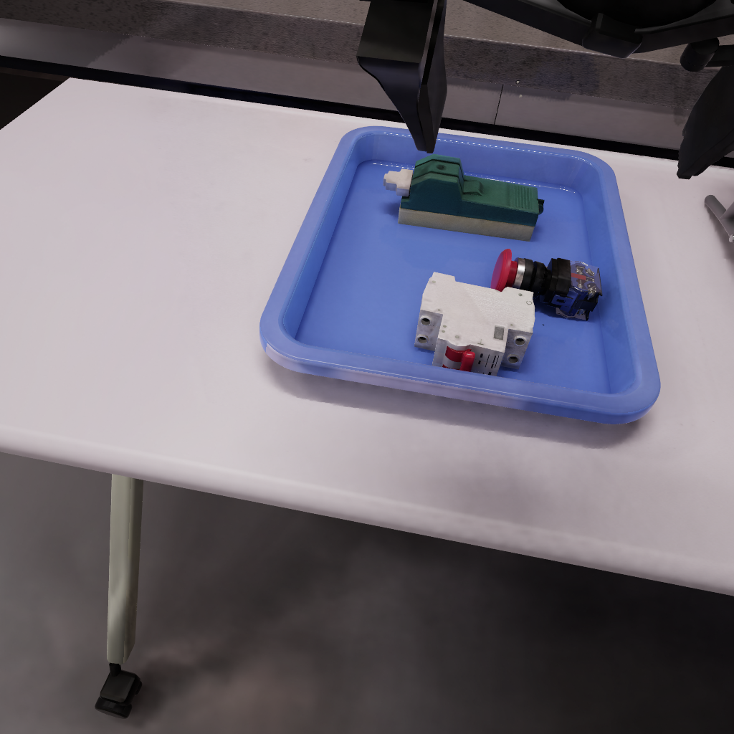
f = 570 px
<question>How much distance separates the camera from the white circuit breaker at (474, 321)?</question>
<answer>15 inches.</answer>
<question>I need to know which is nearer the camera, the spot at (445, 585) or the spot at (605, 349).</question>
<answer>The spot at (605, 349).</answer>
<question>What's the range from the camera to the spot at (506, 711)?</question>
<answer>36 inches.</answer>
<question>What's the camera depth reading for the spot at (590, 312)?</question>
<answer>17 inches.</answer>
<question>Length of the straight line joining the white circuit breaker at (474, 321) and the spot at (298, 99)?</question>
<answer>17 inches.</answer>
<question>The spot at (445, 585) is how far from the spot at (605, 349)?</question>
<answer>30 inches.</answer>
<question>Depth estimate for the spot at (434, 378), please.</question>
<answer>14 inches.</answer>
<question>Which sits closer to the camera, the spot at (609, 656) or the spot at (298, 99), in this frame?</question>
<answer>The spot at (298, 99).</answer>
